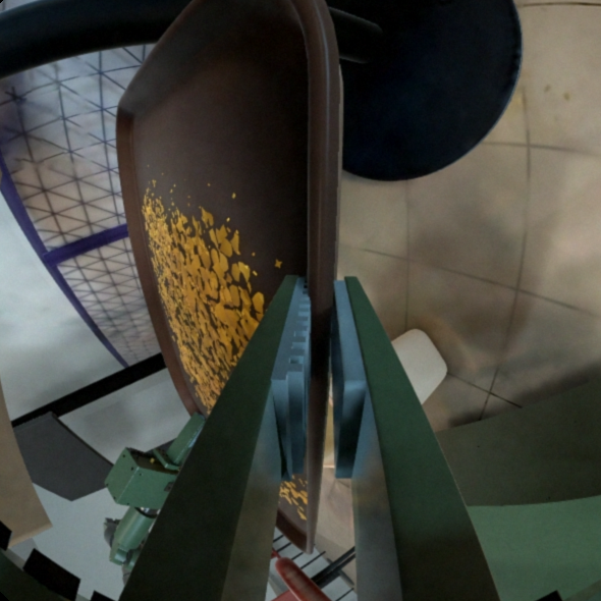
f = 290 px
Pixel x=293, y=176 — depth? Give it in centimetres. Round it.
~8 cm.
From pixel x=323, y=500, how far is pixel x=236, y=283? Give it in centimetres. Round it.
~183 cm.
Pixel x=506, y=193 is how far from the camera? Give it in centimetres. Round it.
~30 cm.
